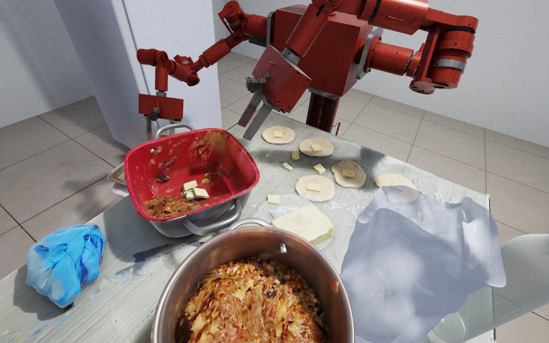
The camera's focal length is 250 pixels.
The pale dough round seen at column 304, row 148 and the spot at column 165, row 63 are twenty-four inches apart.
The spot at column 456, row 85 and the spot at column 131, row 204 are twenty-nine inches apart.
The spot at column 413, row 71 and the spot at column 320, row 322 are thirty inches apart.
